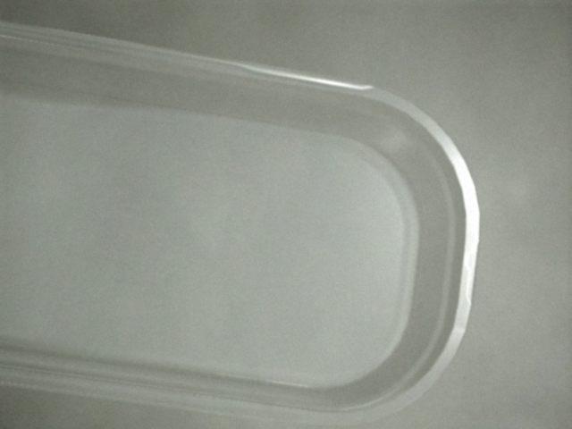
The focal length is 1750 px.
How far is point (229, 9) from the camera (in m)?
0.605
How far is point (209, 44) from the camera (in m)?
0.602
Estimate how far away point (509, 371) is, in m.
0.608
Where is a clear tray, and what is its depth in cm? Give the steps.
Location: (122, 206)
Opposite edges: (202, 411), (250, 62)
Size in the image = √((250 - 202)² + (411 - 62)²) = 352 px
Physical size ≈ 11.4 cm
Depth = focal length × physical size / size in the image = 1750 × 11.4 / 352 = 56.7 cm
